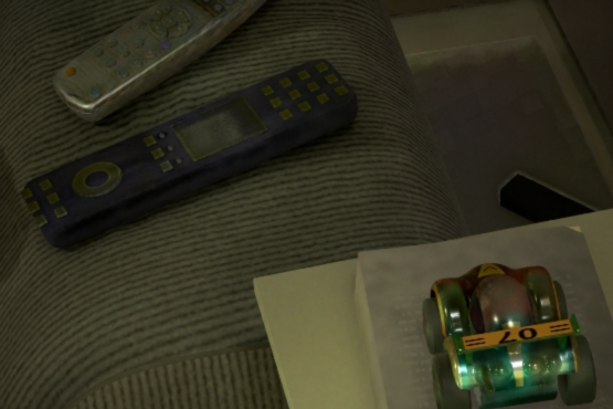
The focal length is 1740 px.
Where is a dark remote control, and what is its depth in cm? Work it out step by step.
Position in the image: (228, 134)
Opposite edges: (34, 219), (349, 84)
Span in the image = sqrt((349 - 34)^2 + (219 - 84)^2) = 343 px
True span ≈ 19.7 cm
Distance from the camera = focal length * true span / span in the image = 1740 * 19.7 / 343 = 99.9 cm
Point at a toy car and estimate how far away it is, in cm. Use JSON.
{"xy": [513, 346], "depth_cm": 71.4}
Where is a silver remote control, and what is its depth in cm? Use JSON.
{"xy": [130, 55], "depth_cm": 105.3}
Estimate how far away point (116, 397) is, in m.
0.93
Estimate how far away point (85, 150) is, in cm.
104.7
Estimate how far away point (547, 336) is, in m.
0.70
